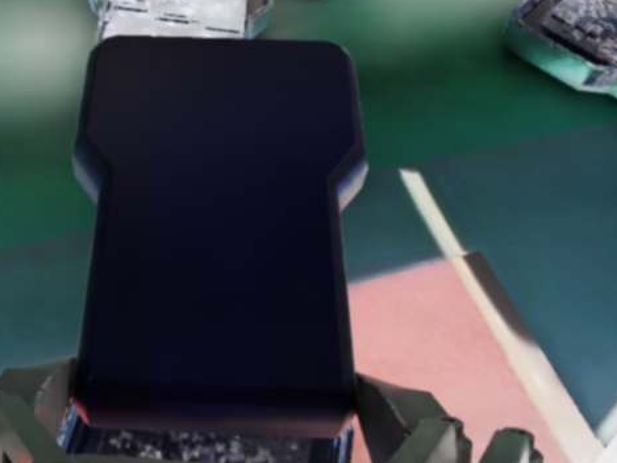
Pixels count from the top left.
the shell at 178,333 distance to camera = 21.7 centimeters
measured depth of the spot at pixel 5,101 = 38.9 centimeters
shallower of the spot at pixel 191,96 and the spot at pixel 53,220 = the spot at pixel 191,96
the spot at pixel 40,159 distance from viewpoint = 37.3 centimeters
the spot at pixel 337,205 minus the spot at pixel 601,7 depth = -23.9 centimeters
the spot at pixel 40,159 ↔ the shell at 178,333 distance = 19.5 centimeters
